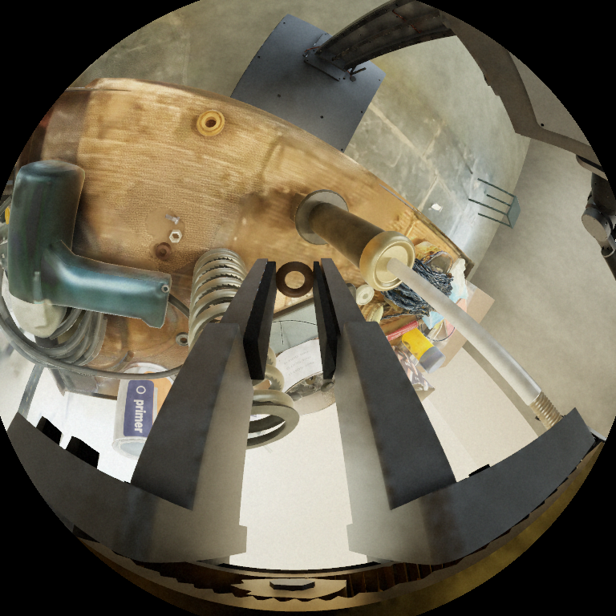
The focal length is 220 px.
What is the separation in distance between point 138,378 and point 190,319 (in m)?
0.15

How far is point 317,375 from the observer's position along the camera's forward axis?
39.9 cm

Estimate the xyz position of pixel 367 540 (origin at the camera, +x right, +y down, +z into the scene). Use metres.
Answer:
(0.008, 0.031, 0.018)

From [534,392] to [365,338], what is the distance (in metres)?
0.09

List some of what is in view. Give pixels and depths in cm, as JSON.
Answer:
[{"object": "yellow bottle", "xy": [411, 337], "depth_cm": 49.5}, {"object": "brown flanged cylinder", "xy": [330, 222], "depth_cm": 17.2}, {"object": "grey cord", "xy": [143, 376], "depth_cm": 21.8}, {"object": "dark ring", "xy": [287, 292], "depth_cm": 8.3}]

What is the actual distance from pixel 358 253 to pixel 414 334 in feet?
1.40

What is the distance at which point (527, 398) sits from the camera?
2.18 inches

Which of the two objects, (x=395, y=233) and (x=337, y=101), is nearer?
(x=395, y=233)

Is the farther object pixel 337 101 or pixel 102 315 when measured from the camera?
pixel 337 101

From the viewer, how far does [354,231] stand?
148 mm

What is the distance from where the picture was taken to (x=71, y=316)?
0.17 m

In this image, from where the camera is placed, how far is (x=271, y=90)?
52.2cm

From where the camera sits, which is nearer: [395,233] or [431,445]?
[431,445]

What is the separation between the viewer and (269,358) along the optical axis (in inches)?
5.80

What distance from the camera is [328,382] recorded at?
0.43m

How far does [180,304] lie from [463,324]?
0.23 m

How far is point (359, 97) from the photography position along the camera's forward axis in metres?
0.62

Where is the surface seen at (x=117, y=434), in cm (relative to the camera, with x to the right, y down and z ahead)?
(-25.7, 17.1, 19.1)
